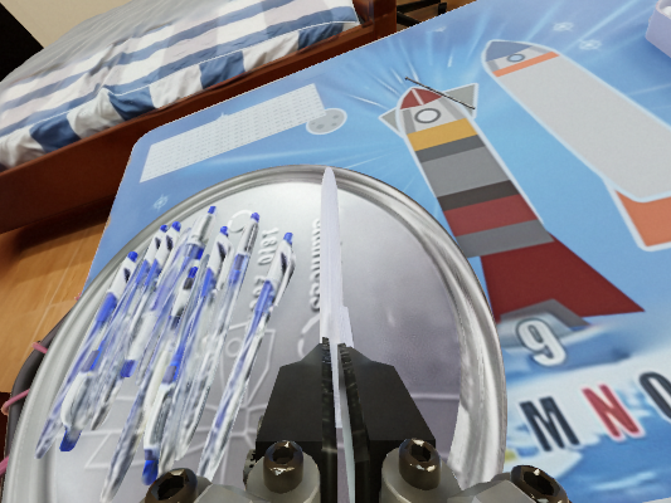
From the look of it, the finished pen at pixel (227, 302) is 152 mm from the camera.
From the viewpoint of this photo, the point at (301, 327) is 145 mm away.
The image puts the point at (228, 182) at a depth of 216 mm.
